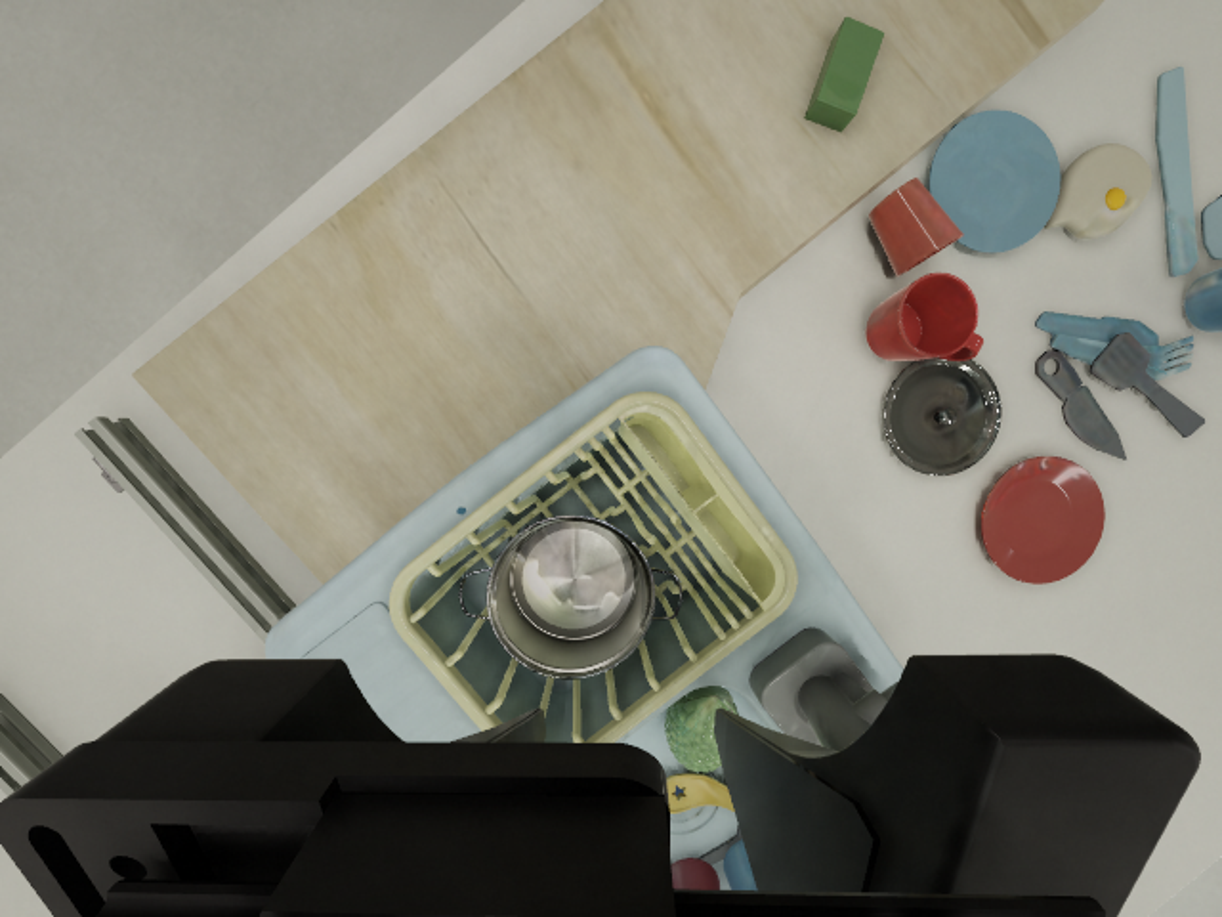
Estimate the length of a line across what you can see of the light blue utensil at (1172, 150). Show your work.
Real span ≈ 15.7 cm
Edge pixels: (1167, 70), (1182, 274)
Apparent span = √((1182 − 1167)² + (274 − 70)²) = 205 px
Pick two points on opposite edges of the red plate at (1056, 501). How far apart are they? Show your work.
Real span ≈ 10.5 cm
Edge pixels: (1043, 457), (1043, 584)
Apparent span = 584 − 457 = 127 px
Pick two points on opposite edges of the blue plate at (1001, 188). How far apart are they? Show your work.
Real span ≈ 10.4 cm
Edge pixels: (994, 110), (994, 251)
Apparent span = 251 − 110 = 141 px
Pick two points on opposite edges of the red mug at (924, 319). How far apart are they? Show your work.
Real span ≈ 5.9 cm
Edge pixels: (924, 275), (924, 358)
Apparent span = 358 − 275 = 83 px
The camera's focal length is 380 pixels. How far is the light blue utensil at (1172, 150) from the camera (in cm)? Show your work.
Distance = focal length × real span ÷ apparent span = 380 × 15.7 ÷ 205 = 29.1 cm
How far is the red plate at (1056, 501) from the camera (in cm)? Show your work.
Distance = focal length × real span ÷ apparent span = 380 × 10.5 ÷ 127 = 31.4 cm
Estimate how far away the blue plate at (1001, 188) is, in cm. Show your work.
Distance = focal length × real span ÷ apparent span = 380 × 10.4 ÷ 141 = 28.0 cm
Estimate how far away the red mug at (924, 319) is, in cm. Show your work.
Distance = focal length × real span ÷ apparent span = 380 × 5.9 ÷ 83 = 27.0 cm
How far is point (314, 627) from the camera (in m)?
0.197
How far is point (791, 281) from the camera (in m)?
0.298
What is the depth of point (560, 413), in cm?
20.0
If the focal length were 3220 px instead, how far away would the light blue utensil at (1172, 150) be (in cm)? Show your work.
Distance = focal length × real span ÷ apparent span = 3220 × 15.7 ÷ 205 = 246.6 cm
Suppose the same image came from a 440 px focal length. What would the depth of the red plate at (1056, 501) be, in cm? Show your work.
Distance = focal length × real span ÷ apparent span = 440 × 10.5 ÷ 127 = 36.4 cm
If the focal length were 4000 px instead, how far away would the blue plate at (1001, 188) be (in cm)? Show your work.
Distance = focal length × real span ÷ apparent span = 4000 × 10.4 ÷ 141 = 295.0 cm
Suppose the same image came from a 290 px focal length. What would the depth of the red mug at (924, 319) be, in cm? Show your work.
Distance = focal length × real span ÷ apparent span = 290 × 5.9 ÷ 83 = 20.6 cm
